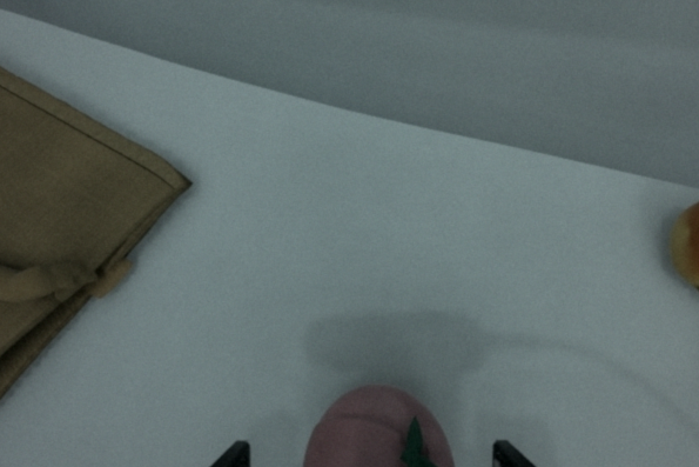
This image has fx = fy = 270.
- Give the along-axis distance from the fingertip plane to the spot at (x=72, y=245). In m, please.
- 0.06 metres.
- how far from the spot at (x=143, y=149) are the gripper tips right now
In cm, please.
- 23 centimetres.
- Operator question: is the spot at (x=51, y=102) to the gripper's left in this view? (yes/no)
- Yes.
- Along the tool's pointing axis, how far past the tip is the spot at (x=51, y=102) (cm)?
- 10 centimetres.
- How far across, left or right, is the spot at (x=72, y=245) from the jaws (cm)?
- Left 18 centimetres.
